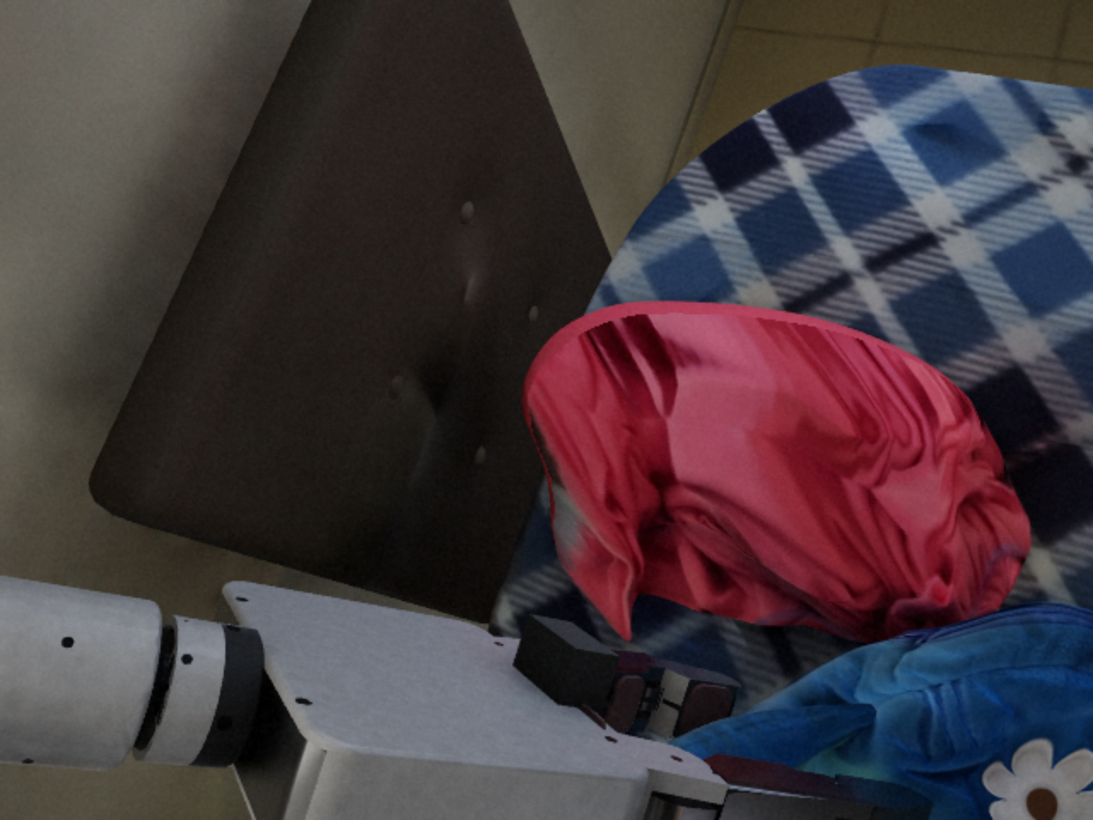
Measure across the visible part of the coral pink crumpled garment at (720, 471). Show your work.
Actual size ≈ 27.4 cm
Edge pixels: (545, 471), (1007, 471)
Apparent size = 1007 − 545 = 462 px
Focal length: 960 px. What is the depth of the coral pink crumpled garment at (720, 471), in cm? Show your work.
Distance = focal length × actual size ÷ apparent size = 960 × 27.4 ÷ 462 = 56.9 cm
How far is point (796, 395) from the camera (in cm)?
57.5
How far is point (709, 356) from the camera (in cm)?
60.6
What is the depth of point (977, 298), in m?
0.60
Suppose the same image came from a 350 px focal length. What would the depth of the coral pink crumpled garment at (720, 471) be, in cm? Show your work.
Distance = focal length × actual size ÷ apparent size = 350 × 27.4 ÷ 462 = 20.8 cm
